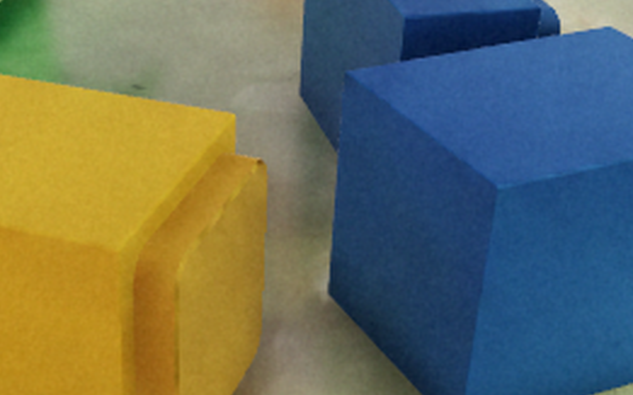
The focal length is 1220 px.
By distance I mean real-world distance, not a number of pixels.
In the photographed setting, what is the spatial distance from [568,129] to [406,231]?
0.81 inches

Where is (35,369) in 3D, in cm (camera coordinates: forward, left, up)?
(11.9, 2.8, -1.7)

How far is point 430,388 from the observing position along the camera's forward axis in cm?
14.2

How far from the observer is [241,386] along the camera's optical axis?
14.5 centimetres

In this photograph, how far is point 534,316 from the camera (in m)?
0.135

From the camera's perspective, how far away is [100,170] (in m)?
0.123

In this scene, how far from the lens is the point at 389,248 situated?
145mm

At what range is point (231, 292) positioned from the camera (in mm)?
130

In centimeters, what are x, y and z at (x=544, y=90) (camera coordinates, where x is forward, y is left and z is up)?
(14.5, -2.6, 1.2)

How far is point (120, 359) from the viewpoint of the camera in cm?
11.5

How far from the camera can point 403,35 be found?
16.6 centimetres
